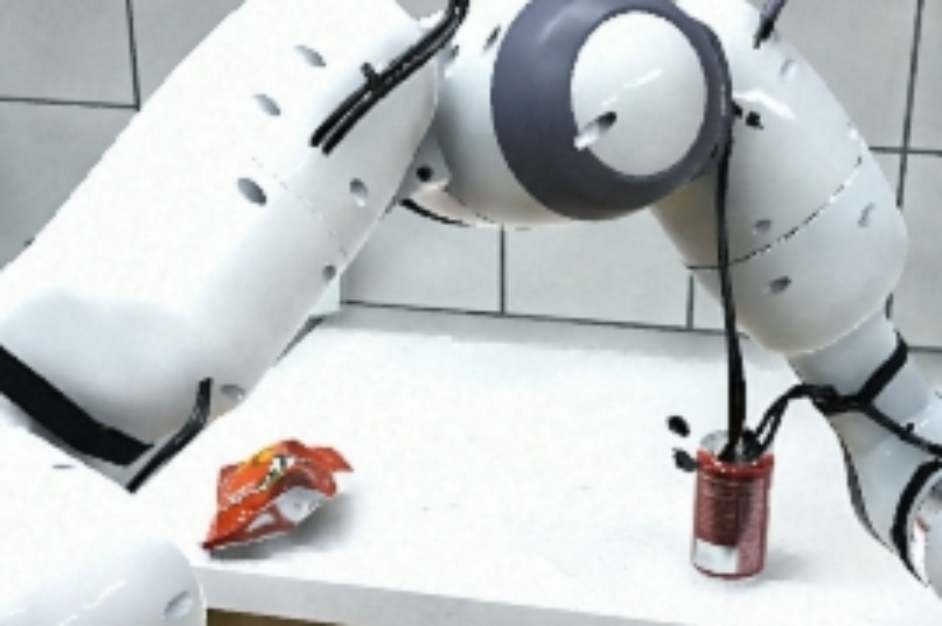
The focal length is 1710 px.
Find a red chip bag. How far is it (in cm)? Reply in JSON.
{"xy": [281, 501], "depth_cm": 130.3}
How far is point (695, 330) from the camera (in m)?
1.80
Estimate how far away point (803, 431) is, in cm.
155.6
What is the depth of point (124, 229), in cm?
69.0
